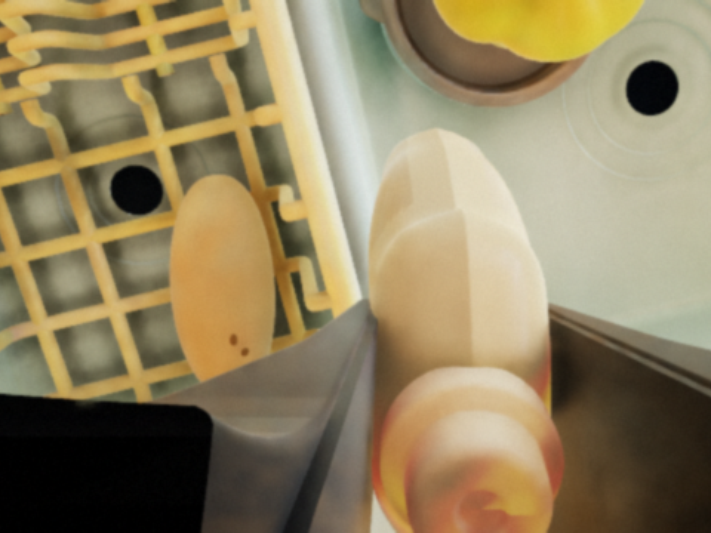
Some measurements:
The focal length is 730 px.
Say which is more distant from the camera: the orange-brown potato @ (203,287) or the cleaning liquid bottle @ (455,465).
the orange-brown potato
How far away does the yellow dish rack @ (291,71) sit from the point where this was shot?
17.1cm
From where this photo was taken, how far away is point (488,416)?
7.2cm
